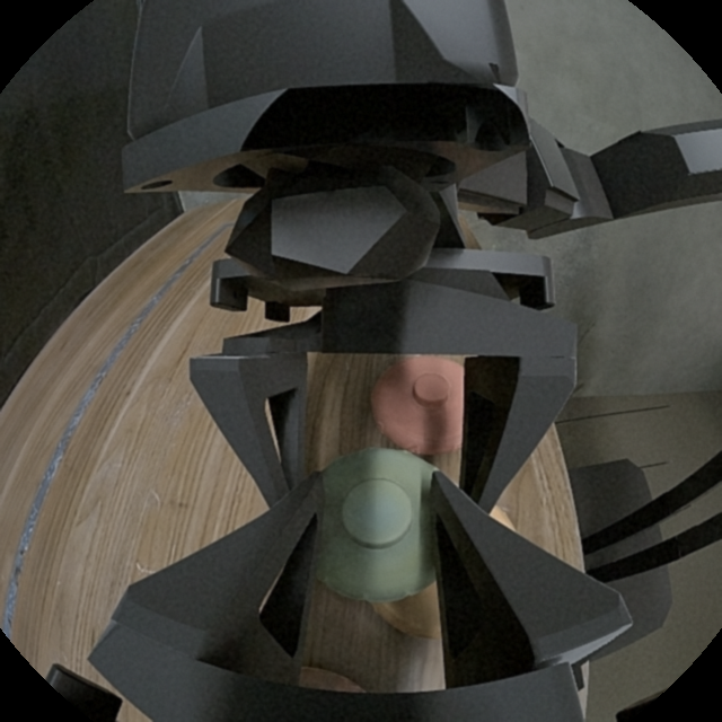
Depth-wise, of point [591, 408] and point [663, 188], the nearer is point [663, 188].
Out of point [318, 627] and point [27, 410], closest to the camera is point [318, 627].
From the camera, point [86, 329] is more distant than point [345, 423] by 0.131 m.
The photo places point [20, 288] at a depth of 0.281 m.
Point [20, 288] and point [86, 329] sit about 0.169 m from each other.
